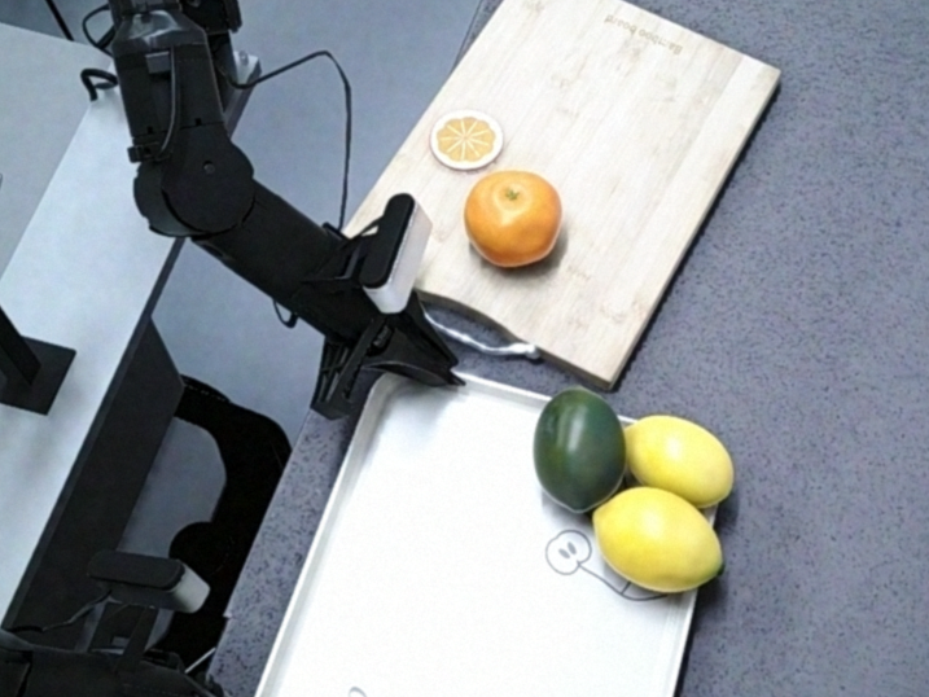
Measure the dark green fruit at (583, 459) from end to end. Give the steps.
Actual span ~ 7.9 cm
Edges: (552, 397), (604, 501)
Span in the image = sqrt((604 - 552)**2 + (501 - 397)**2) = 116 px
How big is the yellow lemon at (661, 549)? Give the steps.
Actual span ~ 7.4 cm
Edges: (631, 489), (681, 590)
Span in the image = sqrt((681 - 631)**2 + (590 - 489)**2) = 113 px
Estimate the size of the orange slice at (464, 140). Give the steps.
Actual span ~ 5.8 cm
Edges: (430, 145), (503, 135)
Span in the image = sqrt((503 - 430)**2 + (145 - 135)**2) = 74 px
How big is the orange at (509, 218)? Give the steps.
Actual span ~ 7.2 cm
Edges: (463, 218), (561, 218)
Span in the image = 561 - 463 = 98 px
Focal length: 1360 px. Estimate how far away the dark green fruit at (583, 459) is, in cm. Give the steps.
Depth = focal length * actual span / span in the image = 1360 * 7.9 / 116 = 92.6 cm
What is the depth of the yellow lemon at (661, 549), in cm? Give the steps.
Depth = focal length * actual span / span in the image = 1360 * 7.4 / 113 = 89.1 cm
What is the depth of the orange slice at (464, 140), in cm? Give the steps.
Depth = focal length * actual span / span in the image = 1360 * 5.8 / 74 = 106.6 cm
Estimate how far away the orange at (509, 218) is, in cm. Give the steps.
Depth = focal length * actual span / span in the image = 1360 * 7.2 / 98 = 99.9 cm
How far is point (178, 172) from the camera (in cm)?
81.1
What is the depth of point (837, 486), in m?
0.98
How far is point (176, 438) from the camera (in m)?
1.59
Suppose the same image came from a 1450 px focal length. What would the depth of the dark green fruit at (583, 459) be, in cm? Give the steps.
Depth = focal length * actual span / span in the image = 1450 * 7.9 / 116 = 98.8 cm
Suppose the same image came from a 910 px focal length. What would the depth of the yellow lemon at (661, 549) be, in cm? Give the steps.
Depth = focal length * actual span / span in the image = 910 * 7.4 / 113 = 59.6 cm
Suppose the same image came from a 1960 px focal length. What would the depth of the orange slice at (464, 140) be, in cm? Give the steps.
Depth = focal length * actual span / span in the image = 1960 * 5.8 / 74 = 153.6 cm
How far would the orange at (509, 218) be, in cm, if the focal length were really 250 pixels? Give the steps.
Depth = focal length * actual span / span in the image = 250 * 7.2 / 98 = 18.4 cm
